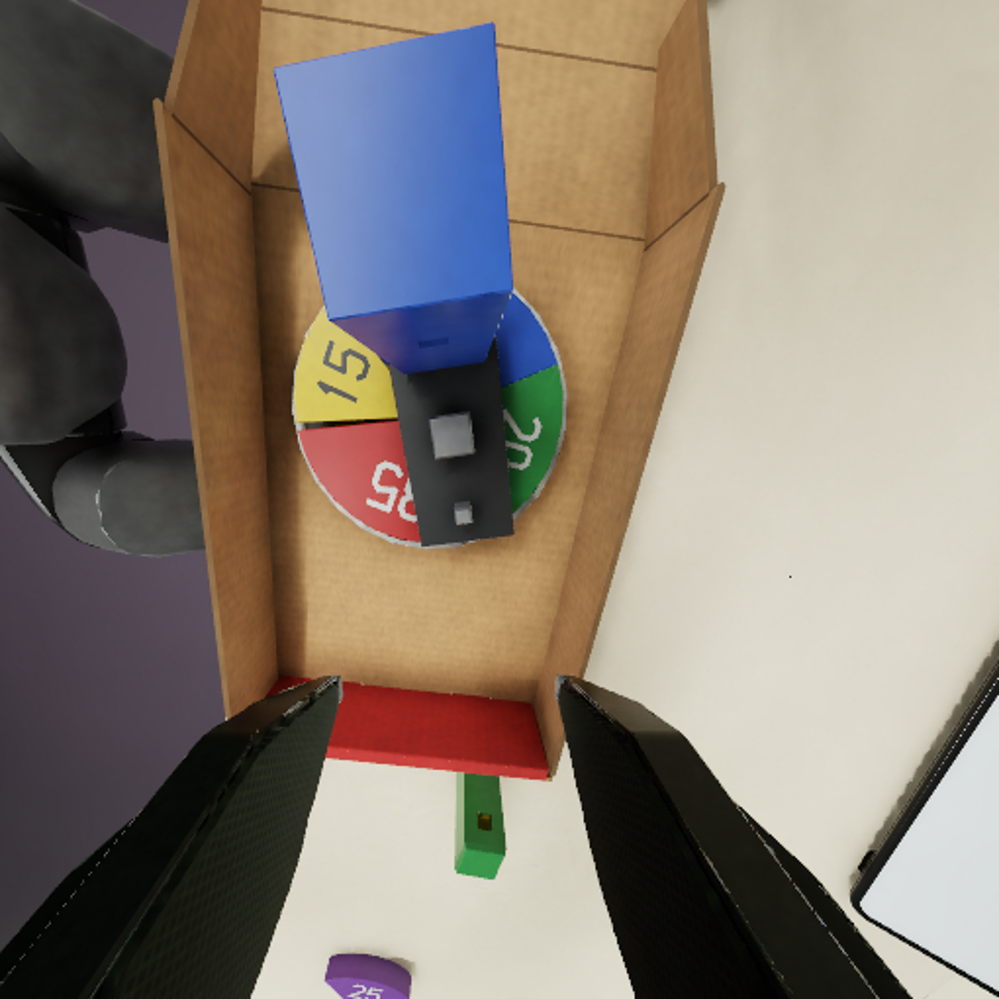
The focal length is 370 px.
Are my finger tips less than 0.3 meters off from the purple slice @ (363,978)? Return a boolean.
False
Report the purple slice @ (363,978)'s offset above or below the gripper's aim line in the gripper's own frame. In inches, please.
14.8 inches down
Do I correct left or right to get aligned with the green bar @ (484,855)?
Right
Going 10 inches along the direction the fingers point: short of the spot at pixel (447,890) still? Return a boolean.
False
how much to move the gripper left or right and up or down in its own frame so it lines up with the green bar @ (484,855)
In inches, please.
0.6 inches right, 5.9 inches down
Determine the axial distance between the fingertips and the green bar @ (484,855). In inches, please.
2.4 inches
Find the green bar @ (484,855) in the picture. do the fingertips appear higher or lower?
Higher
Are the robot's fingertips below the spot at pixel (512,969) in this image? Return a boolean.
False
